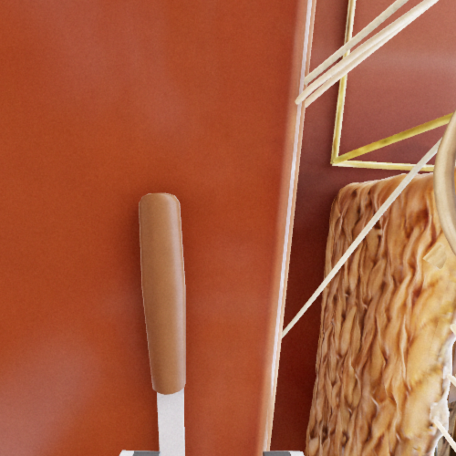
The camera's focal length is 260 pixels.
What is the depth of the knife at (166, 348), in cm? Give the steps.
Actual size ≈ 1.6 cm
Endpoints: (148, 350), (184, 348)
Apparent size = √((184 - 148)² + (350 - 348)²) = 36 px
Distance = focal length × actual size / apparent size = 260 × 1.6 / 36 = 11.6 cm
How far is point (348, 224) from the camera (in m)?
0.21
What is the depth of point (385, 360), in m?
0.17
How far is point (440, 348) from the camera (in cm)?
12.3
